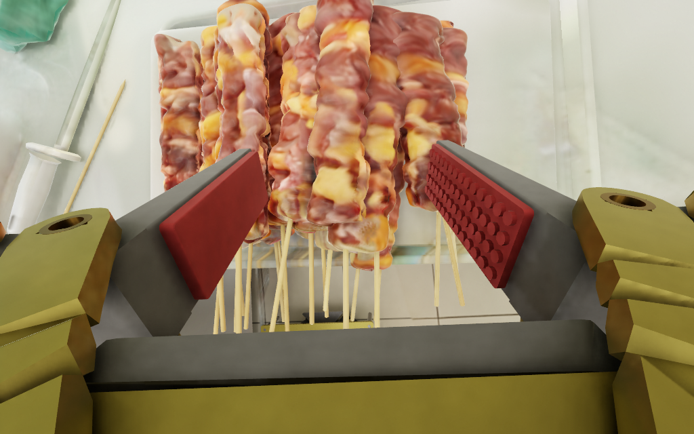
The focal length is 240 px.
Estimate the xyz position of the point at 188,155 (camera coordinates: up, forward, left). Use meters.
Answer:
(0.070, 0.277, 0.181)

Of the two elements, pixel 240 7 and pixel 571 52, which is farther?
pixel 571 52

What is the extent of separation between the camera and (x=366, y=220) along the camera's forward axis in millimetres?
195

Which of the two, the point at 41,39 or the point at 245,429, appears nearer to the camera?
the point at 245,429

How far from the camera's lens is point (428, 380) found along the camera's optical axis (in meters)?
0.021

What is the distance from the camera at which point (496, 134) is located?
10.97 inches

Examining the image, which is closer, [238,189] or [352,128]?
[238,189]

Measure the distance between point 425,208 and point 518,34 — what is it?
0.814 ft

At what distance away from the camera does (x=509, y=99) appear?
0.278 metres

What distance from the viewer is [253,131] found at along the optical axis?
0.667 feet

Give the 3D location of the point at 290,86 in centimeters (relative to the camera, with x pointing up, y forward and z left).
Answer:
(11.6, 21.6, 5.0)

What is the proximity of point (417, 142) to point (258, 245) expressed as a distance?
0.220m

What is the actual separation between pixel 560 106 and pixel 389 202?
0.833ft

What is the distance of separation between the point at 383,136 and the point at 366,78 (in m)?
0.048

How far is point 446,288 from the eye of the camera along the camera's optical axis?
1234 mm

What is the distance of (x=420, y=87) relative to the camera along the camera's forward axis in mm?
208

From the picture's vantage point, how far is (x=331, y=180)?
17.9 cm
